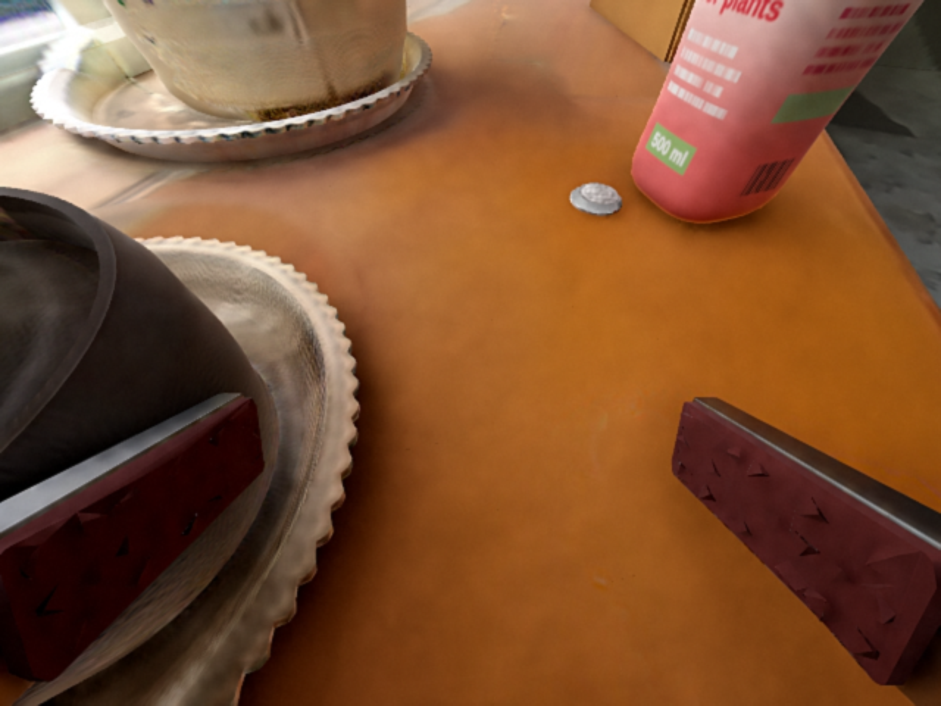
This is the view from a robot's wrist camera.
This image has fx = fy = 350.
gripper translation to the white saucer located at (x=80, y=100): 24 cm left, 13 cm up and 18 cm forward
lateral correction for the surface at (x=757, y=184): right
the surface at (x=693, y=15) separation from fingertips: 18 cm
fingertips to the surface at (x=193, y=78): 16 cm left, 14 cm up and 16 cm forward
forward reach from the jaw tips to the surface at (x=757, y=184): 9 cm
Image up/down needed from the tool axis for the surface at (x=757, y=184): up
